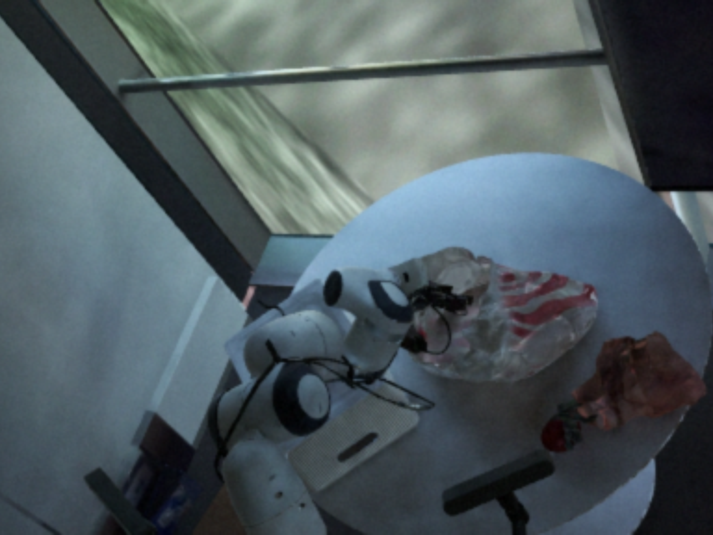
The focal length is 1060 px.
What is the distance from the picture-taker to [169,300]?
3315 millimetres

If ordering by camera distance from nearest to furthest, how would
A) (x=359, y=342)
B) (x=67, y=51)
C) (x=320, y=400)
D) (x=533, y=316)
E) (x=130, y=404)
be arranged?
1. (x=320, y=400)
2. (x=359, y=342)
3. (x=533, y=316)
4. (x=67, y=51)
5. (x=130, y=404)

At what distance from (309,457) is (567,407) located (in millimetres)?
525

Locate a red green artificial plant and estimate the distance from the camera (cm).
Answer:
[552, 435], 201.9 cm

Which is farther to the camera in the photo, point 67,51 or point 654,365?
point 67,51

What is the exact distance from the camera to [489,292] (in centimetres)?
214.4

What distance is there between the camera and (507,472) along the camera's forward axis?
154.0cm

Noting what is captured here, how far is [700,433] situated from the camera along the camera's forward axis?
9.067ft

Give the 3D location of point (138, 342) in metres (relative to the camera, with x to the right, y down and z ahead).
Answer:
(-0.657, 0.227, 3.195)

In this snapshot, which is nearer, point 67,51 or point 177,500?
point 67,51

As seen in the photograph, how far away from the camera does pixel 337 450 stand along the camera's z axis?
217.4 cm

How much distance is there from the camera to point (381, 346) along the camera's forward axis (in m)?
1.96

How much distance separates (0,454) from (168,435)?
24.43 inches

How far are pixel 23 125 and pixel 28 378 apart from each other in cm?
66.8

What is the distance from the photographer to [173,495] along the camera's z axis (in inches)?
125.61

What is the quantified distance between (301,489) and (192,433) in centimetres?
183.5

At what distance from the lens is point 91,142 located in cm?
299.5

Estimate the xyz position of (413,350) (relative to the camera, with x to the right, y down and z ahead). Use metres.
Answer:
(0.110, 0.161, 2.068)
